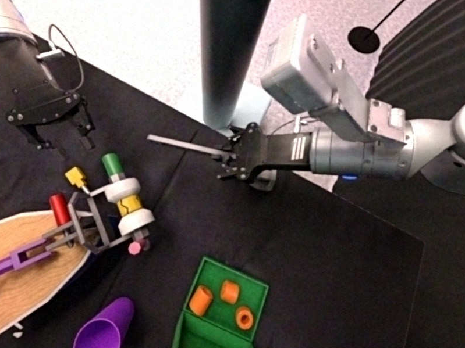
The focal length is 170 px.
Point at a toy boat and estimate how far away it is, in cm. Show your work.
Position in the image: (21, 245)
Edges: (8, 217), (58, 293)
Size in pixels = √((58 − 8)² + (293 − 217)²) = 91 px
Real size ≈ 14.2 cm
Depth = focal length × real size ÷ size in pixels = 170 × 14.2 ÷ 91 = 26.5 cm
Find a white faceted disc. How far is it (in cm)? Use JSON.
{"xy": [123, 187], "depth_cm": 25.5}
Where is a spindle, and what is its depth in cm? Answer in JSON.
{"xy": [110, 162], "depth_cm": 27.4}
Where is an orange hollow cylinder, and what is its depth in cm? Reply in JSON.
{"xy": [198, 300], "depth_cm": 30.6}
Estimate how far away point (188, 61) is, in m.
1.327
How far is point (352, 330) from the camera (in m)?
0.340
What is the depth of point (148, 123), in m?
0.409
